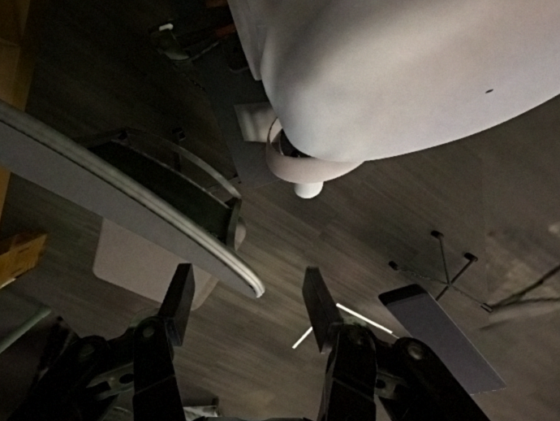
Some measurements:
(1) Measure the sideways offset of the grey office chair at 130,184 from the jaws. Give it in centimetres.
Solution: 7.8 cm to the left, more or less.
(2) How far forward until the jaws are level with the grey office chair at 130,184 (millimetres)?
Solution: Approx. 32 mm.
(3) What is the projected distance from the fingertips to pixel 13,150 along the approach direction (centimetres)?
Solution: 5.4 cm ahead.
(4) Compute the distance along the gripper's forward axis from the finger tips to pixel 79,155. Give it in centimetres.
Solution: 3.2 cm.
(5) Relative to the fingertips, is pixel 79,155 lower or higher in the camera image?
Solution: Pixel 79,155 is higher in the camera image.
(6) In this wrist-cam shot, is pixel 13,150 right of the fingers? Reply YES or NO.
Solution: NO
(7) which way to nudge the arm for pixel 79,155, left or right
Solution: It's left for pixel 79,155.
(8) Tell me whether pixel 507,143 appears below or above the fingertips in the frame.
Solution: In the frame, pixel 507,143 is above the fingertips.
